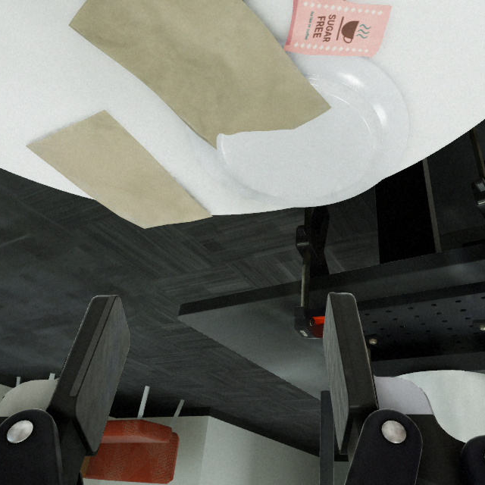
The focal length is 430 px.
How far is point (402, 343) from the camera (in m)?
0.58
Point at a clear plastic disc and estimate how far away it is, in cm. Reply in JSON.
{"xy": [371, 145], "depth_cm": 35.2}
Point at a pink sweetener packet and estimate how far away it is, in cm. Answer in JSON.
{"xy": [348, 33], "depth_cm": 28.1}
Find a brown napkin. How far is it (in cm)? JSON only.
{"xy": [258, 79], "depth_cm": 30.8}
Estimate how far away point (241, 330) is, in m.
0.63
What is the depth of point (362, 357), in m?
0.10
